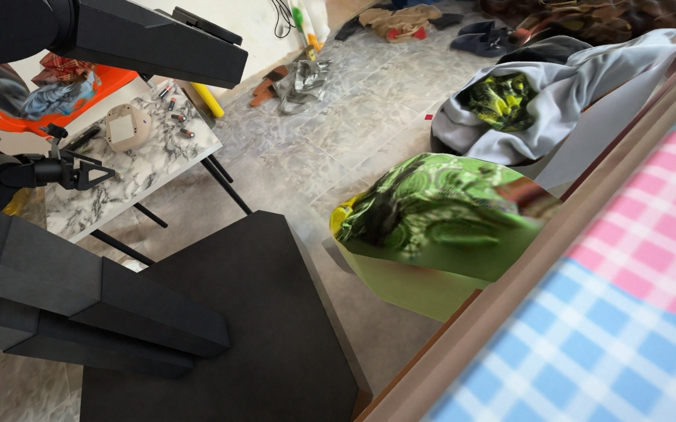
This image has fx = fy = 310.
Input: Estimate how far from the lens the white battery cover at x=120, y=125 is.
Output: around 87.0 cm
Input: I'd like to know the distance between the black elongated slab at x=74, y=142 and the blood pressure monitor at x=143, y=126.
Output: around 25.8 cm
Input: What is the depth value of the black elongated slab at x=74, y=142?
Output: around 94.5 cm
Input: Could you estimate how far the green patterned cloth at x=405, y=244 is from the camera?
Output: around 57.9 cm
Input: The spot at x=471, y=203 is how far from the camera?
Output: around 56.7 cm
